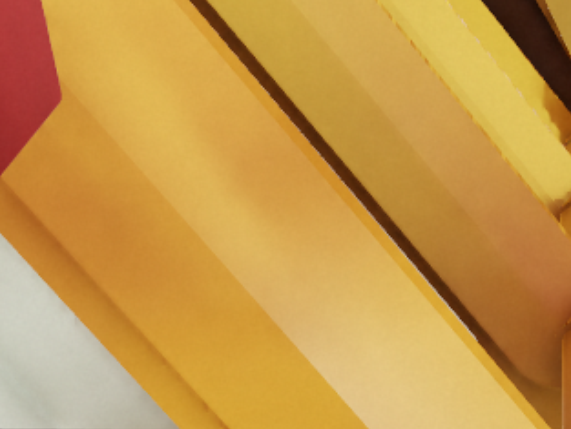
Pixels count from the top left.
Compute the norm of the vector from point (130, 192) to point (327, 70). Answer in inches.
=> 6 in
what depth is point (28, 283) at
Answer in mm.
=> 357 mm
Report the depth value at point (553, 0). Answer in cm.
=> 49 cm
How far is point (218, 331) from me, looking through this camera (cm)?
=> 15 cm
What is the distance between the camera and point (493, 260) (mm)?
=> 278 mm
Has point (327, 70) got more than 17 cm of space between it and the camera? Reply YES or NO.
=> YES
